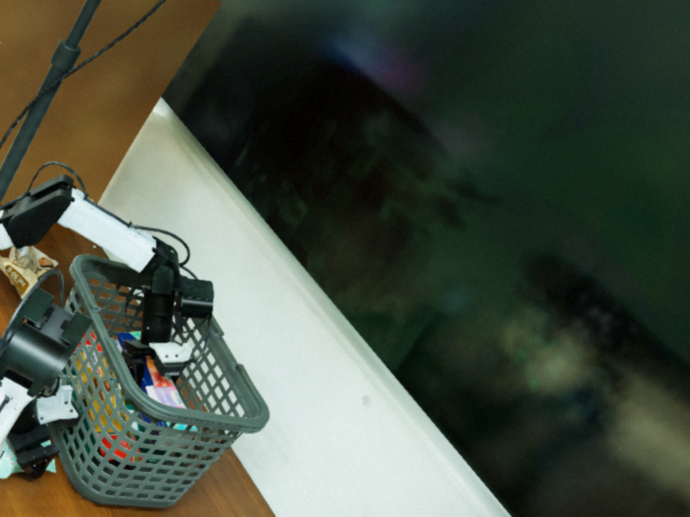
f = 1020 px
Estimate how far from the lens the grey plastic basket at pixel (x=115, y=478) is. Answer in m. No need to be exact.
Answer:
1.7
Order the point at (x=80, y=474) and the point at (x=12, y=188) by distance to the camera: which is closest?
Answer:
point at (x=80, y=474)
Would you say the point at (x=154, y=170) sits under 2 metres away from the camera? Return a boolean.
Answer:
False
